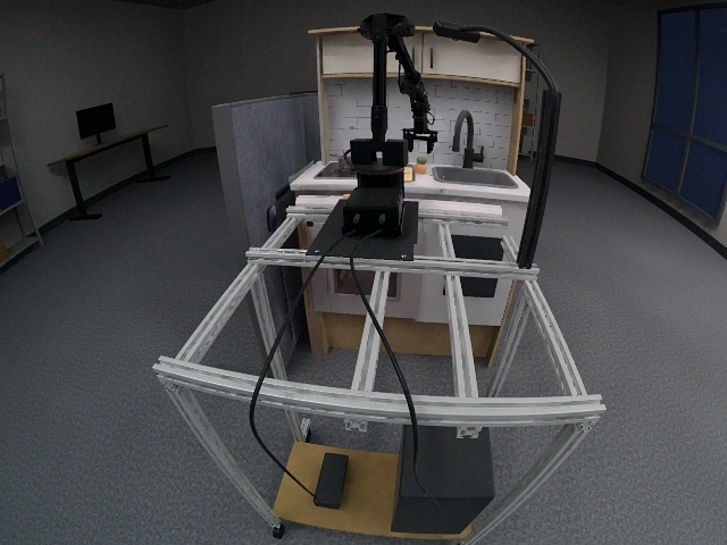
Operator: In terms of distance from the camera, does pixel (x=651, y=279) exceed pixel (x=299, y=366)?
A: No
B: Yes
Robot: B
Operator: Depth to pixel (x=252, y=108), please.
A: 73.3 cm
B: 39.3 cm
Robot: A
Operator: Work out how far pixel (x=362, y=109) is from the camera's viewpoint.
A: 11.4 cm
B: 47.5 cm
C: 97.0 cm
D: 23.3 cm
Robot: C
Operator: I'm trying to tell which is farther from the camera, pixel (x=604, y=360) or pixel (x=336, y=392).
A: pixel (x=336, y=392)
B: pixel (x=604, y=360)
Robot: B
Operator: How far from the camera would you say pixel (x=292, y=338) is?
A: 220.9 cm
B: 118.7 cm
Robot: B
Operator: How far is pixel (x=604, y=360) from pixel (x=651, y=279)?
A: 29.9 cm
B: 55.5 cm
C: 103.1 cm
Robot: C
